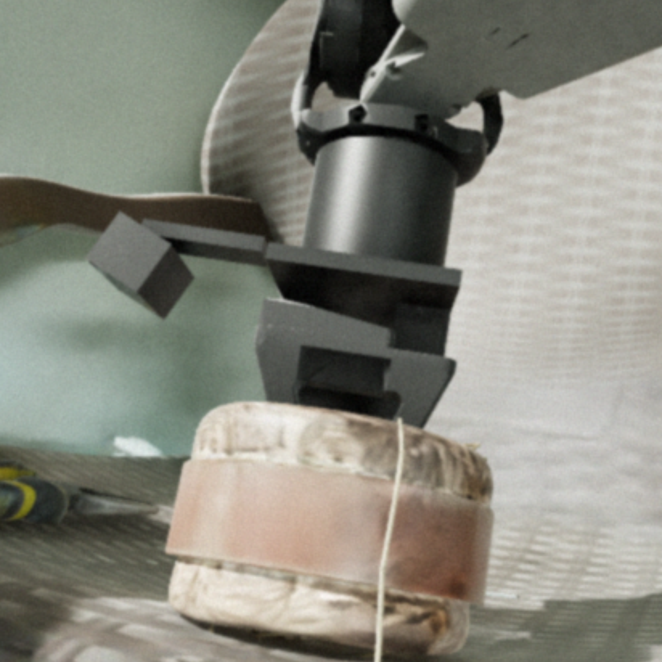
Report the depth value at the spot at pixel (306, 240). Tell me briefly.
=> It's roughly 12.7 in from the lens.
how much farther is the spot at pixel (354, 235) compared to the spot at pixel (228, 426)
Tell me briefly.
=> The spot at pixel (354, 235) is farther by 2.3 in.
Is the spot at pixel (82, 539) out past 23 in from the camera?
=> no
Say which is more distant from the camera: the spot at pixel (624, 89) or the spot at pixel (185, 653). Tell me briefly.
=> The spot at pixel (624, 89) sits farther back.
